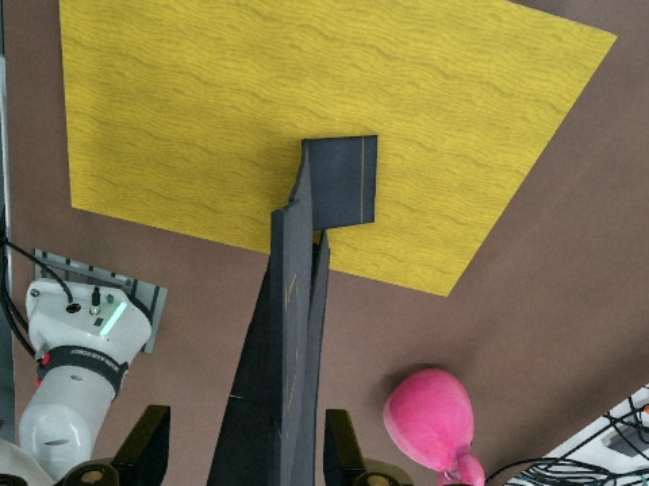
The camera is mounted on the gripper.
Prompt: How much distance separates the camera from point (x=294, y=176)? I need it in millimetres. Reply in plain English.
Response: Seen from the camera, point (x=294, y=176) lies at a depth of 538 millimetres.

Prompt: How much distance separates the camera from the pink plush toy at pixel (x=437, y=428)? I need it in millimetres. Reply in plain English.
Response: Seen from the camera, the pink plush toy at pixel (x=437, y=428) lies at a depth of 811 millimetres.

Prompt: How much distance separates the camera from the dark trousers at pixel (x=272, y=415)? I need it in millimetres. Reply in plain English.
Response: Seen from the camera, the dark trousers at pixel (x=272, y=415) lies at a depth of 143 millimetres.

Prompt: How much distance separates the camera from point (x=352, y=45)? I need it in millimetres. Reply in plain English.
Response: Seen from the camera, point (x=352, y=45) lies at a depth of 450 millimetres.

